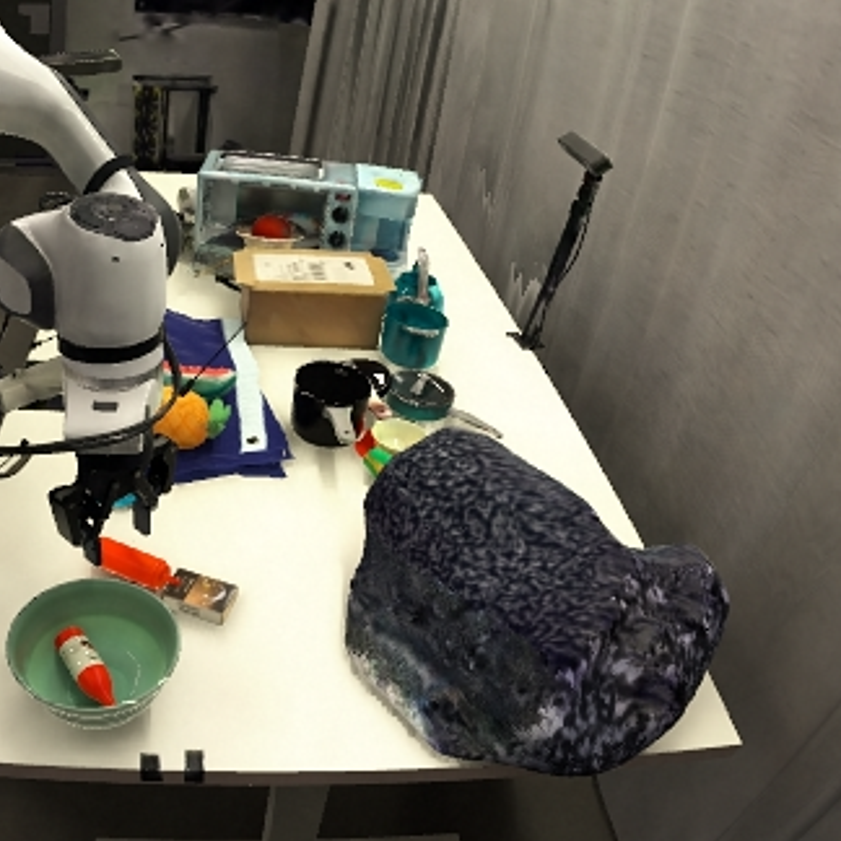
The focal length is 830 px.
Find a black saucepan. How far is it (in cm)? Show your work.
Position in the image: (315, 408)
Edges: (293, 397), (365, 411)
Apparent span = sqrt((365 - 293)^2 + (411 - 397)^2) = 73 px
Real span: about 10.5 cm
Distance = focal length * real span / apparent span = 830 * 10.5 / 73 = 119.4 cm
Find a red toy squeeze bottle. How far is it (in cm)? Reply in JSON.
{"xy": [128, 567], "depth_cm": 91.5}
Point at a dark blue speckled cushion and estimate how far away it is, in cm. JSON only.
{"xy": [590, 658], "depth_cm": 76.4}
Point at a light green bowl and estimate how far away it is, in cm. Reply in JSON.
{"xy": [115, 606], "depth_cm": 82.4}
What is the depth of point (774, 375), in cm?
114.6
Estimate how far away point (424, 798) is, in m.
1.631
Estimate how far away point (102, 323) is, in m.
0.607
